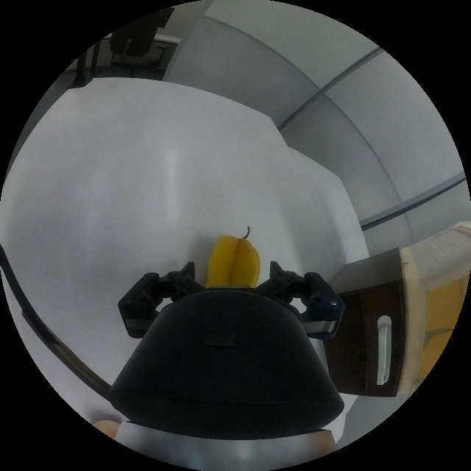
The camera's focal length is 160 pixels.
[request] Which way and how far, horizontally and vertically, to line the fingers up with the point at (350, 281)? Answer in a sentence.
[reply] Go 27.2 cm to the right and 8.6 cm down.
[request] In the eye-in-hand camera, how far vertically is the point at (342, 360) from the gripper's approach line? Answer in a sentence.
[reply] Shift 27.8 cm down to line up.
[request] In the direction the gripper is pointing, how far off is the point at (350, 281)? Answer in a sentence.
[reply] That'd be 10.1 cm.
[request] How far left/right must the TCP travel to sit in line with the point at (350, 319)? Tell me briefly.
[reply] Just about 24.5 cm to the right.
[request] In image terms, is the point at (342, 360) left of the end effector? Reply YES or NO.
[reply] NO.
